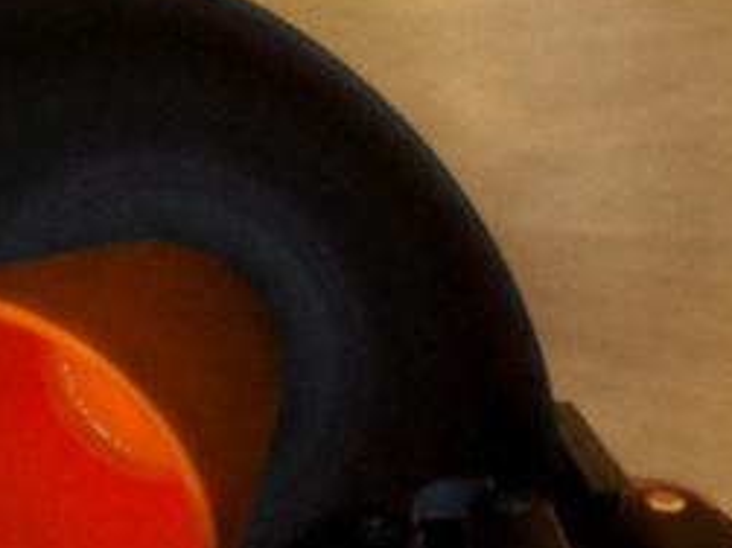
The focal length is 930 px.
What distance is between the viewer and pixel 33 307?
12.4cm

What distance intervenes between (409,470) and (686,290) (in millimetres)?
80

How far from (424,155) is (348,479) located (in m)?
0.103

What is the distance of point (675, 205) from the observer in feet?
0.720

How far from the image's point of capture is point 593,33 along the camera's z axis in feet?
0.702

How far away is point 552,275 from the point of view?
227 millimetres

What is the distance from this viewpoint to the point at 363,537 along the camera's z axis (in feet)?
0.371

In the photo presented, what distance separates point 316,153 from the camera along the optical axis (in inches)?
7.28

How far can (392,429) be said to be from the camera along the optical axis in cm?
20.4

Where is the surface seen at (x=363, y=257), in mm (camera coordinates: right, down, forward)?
(-1, -3, 196)

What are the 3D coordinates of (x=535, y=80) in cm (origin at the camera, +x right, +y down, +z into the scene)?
(3.9, -4.4, 21.8)

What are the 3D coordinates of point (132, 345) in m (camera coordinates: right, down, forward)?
(-0.033, 0.010, 0.131)

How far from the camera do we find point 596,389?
23.2cm

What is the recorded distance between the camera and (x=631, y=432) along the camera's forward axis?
0.764ft
